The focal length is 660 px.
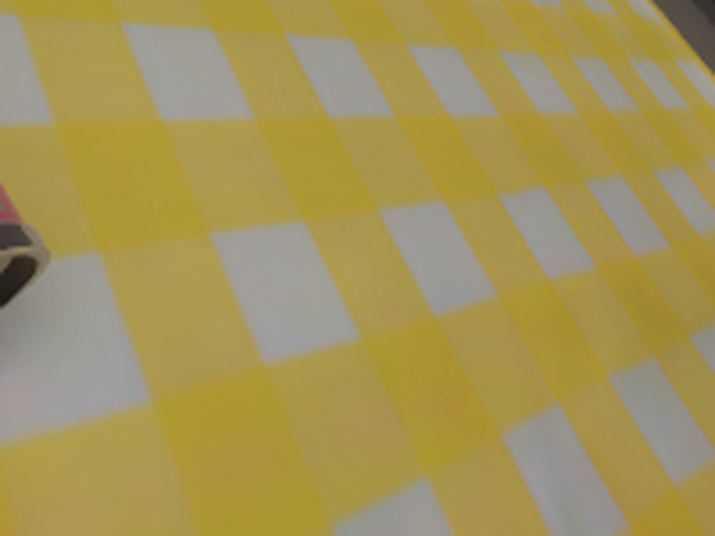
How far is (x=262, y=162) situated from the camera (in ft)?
0.511

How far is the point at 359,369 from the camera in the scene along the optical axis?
150mm

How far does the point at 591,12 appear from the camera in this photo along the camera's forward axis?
1.206ft

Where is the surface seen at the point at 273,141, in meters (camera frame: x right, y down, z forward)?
(-0.022, -0.031, 0.162)

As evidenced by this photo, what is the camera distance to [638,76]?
361 mm

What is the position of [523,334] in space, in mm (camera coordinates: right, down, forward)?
(33, 15, 199)

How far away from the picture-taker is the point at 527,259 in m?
0.218

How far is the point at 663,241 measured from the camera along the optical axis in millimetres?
286

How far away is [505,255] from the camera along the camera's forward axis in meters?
0.211

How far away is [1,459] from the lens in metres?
0.087

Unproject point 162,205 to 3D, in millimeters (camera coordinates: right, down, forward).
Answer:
(-39, -12, 128)

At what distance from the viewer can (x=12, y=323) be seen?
9.5 cm
